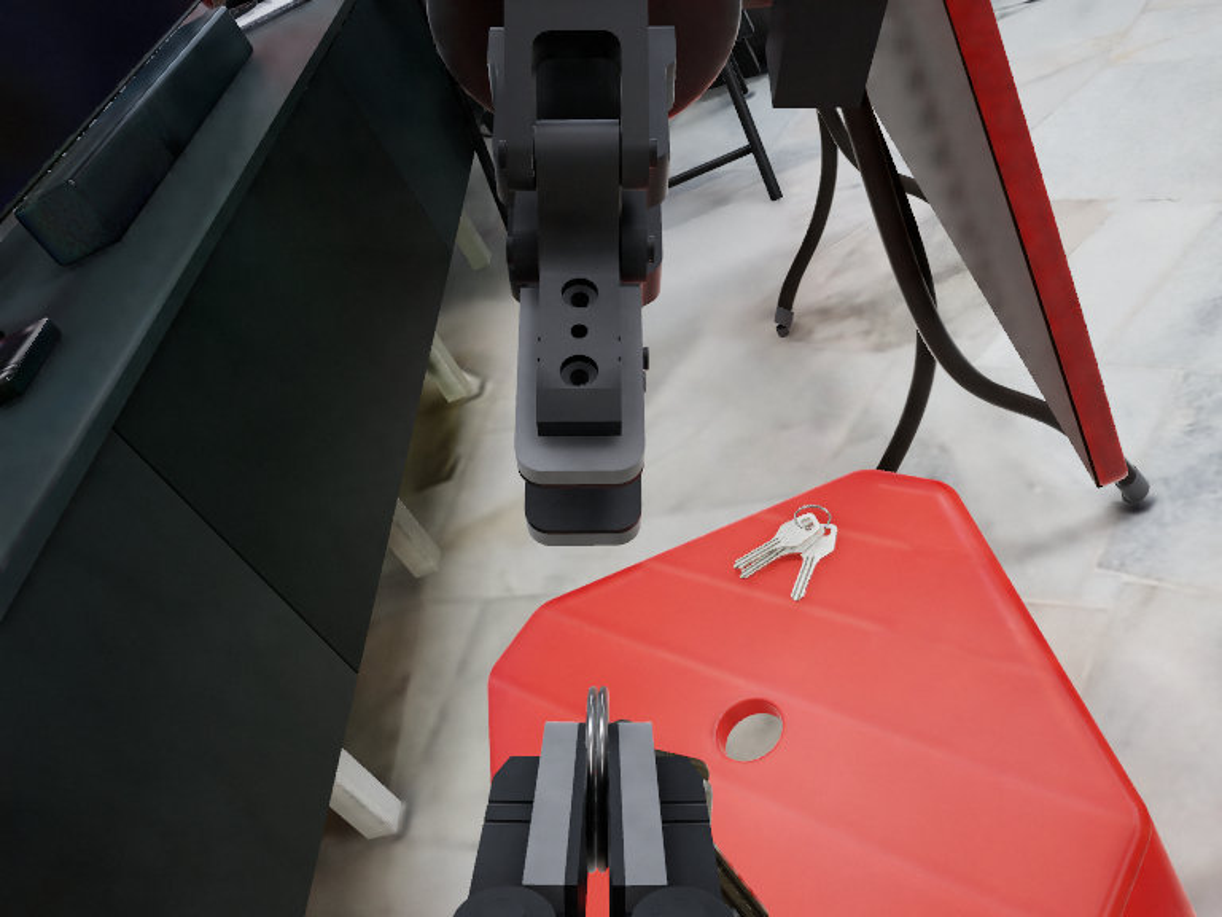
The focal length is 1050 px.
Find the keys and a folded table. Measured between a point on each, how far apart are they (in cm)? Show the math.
Keys: pixel (599, 749), depth ≈ 15.1 cm
Folded table: pixel (993, 196), depth ≈ 64.5 cm
Offset in the image plane ≈ 31.2 cm
Depth offset = 64.5 − 15.1 = 49.4 cm
Total distance = √(offset in the image plane² + depth offset²) = √(31.2² + 49.4²) = 58.4 cm
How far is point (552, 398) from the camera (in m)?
0.173
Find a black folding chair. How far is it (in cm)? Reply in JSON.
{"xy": [754, 147], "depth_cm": 172.3}
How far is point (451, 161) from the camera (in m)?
1.707
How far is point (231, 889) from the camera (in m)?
0.748
